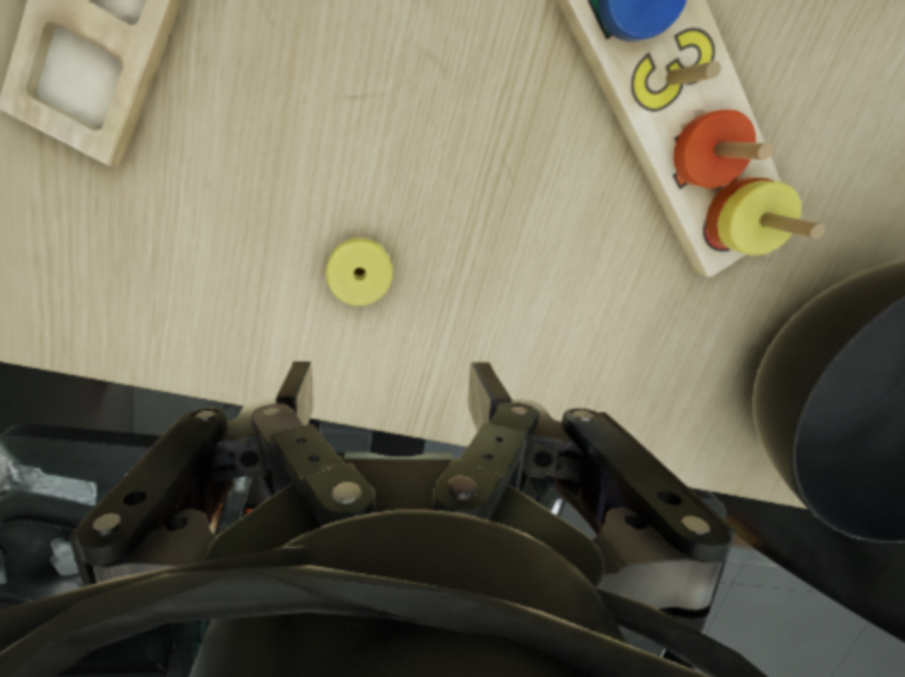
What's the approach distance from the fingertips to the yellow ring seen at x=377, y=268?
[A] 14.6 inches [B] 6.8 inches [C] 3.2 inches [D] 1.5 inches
[C] 3.2 inches
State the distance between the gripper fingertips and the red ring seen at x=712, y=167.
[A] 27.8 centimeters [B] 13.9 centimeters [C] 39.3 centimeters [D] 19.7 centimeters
[D] 19.7 centimeters
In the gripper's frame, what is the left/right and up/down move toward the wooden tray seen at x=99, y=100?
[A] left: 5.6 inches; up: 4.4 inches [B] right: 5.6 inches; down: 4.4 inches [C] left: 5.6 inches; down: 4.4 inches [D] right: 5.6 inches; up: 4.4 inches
[A] left: 5.6 inches; up: 4.4 inches
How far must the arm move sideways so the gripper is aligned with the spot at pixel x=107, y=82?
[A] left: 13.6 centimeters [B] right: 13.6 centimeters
[A] left: 13.6 centimeters
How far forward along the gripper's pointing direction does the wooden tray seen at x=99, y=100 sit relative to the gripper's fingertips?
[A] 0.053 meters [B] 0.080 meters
[B] 0.080 meters
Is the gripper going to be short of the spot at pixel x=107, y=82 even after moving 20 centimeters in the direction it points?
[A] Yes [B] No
[B] No
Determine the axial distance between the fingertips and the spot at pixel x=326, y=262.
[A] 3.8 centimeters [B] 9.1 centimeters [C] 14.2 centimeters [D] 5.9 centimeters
[B] 9.1 centimeters
